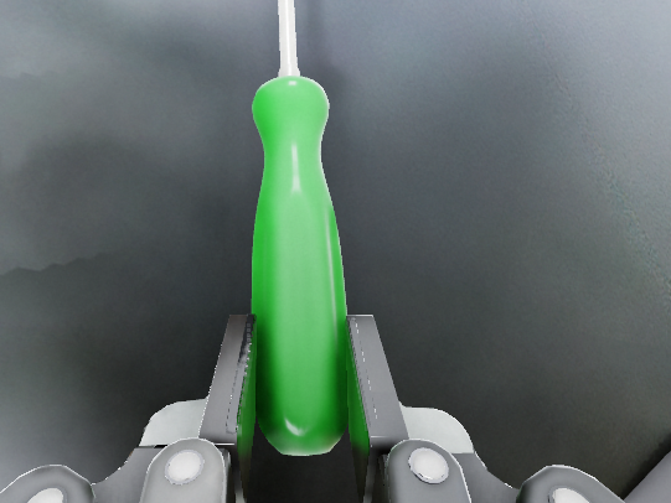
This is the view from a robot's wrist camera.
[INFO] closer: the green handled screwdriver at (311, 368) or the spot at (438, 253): the green handled screwdriver at (311, 368)
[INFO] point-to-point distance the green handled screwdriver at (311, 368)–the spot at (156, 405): 9.6cm
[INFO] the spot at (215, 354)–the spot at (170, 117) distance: 10.6cm
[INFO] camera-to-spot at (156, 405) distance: 15.3cm
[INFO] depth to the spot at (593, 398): 22.2cm
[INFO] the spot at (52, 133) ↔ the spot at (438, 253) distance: 18.2cm
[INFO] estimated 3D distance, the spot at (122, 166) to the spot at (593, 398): 25.5cm
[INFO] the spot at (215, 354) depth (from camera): 16.4cm
